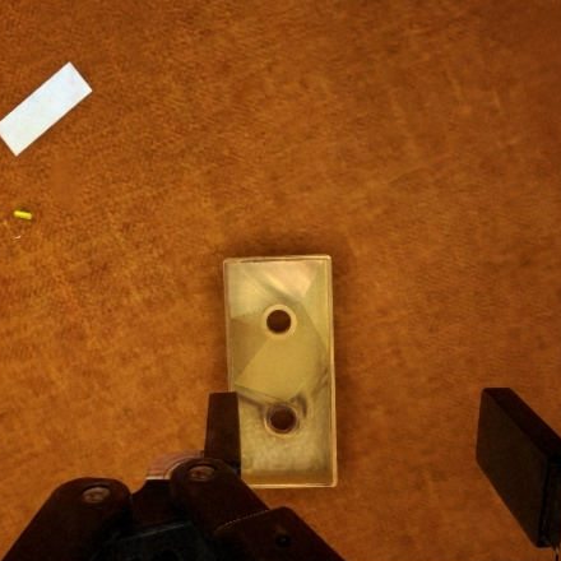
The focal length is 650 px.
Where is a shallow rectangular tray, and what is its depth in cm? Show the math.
Pixel: (296, 374)
Endpoints: (277, 256), (284, 488)
Span in the image = √((284 − 277)² + (488 − 256)²) = 232 px
True span ≈ 8.9 cm
Depth = focal length × true span / span in the image = 650 × 8.9 / 232 = 24.9 cm
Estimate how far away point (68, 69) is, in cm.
23.6
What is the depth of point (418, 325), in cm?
25.1
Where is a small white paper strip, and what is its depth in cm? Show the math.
Pixel: (32, 116)
Endpoints: (5, 141), (81, 75)
Span in the image = √((81 − 5)² + (141 − 75)²) = 101 px
True span ≈ 3.7 cm
Depth = focal length × true span / span in the image = 650 × 3.7 / 101 = 23.8 cm
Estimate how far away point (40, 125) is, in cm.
23.8
